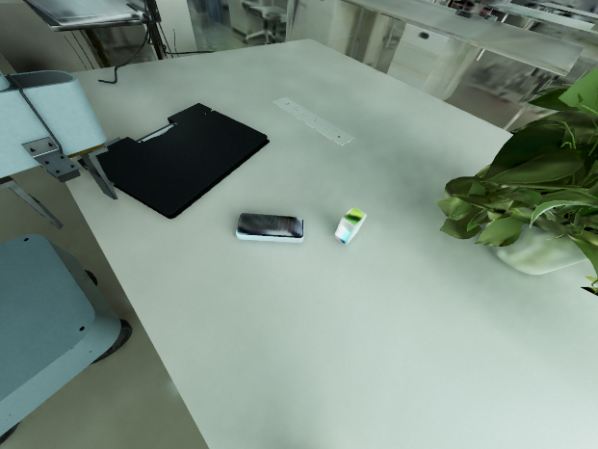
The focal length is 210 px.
Q: The black folder seen at x=194, y=142 or the green potted plant seen at x=568, y=180: which one is nearer the camera?
A: The green potted plant.
Q: what is distance between the white power strip seen at x=330, y=130 and the black folder seen at x=194, y=142
A: 37.9 cm.
Q: Between the white power strip seen at x=330, y=130 and the small white box seen at x=346, y=234, which is nearer the lens?
A: The small white box.
Q: how far is the surface at x=133, y=69 from the green potted plant seen at x=568, y=180 in real life
A: 114.5 cm.
Q: The surface at x=70, y=2 — depth?
A: 64.4 cm.
Q: How far away does the surface at x=133, y=69 sit from the point where this was shot?
A: 73.3 cm.
